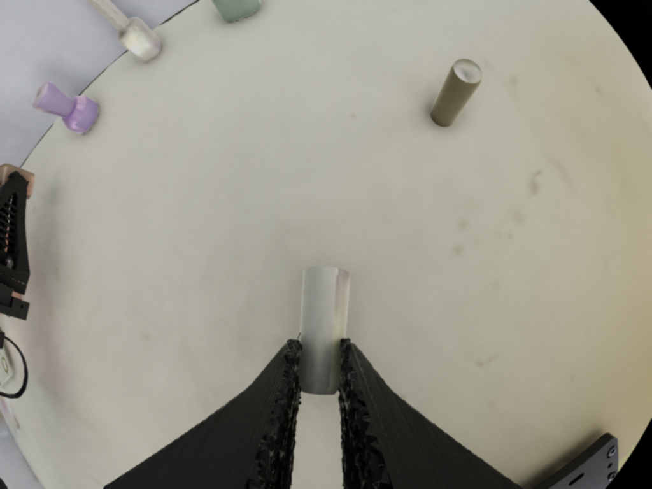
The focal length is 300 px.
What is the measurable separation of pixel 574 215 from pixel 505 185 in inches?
2.30

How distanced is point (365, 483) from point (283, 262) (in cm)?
13.7

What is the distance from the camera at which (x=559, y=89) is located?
0.155 metres

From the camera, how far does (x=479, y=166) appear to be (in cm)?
16.1

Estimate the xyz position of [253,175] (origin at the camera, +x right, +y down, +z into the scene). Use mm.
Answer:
(-44, -42, 176)

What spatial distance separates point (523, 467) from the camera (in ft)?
0.483

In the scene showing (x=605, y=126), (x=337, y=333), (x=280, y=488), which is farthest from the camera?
(x=605, y=126)

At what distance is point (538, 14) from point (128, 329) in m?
0.416

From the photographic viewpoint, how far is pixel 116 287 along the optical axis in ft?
0.606

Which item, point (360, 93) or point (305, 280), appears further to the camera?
point (360, 93)

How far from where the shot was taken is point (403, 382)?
6.35 inches

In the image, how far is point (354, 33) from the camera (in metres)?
0.173

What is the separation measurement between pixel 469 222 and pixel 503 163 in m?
0.046

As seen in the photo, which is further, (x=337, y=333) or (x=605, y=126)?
(x=605, y=126)

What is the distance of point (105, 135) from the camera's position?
0.192m

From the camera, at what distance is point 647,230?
14.2cm

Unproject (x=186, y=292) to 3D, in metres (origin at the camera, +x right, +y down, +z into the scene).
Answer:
(-0.089, 0.031, 0.178)
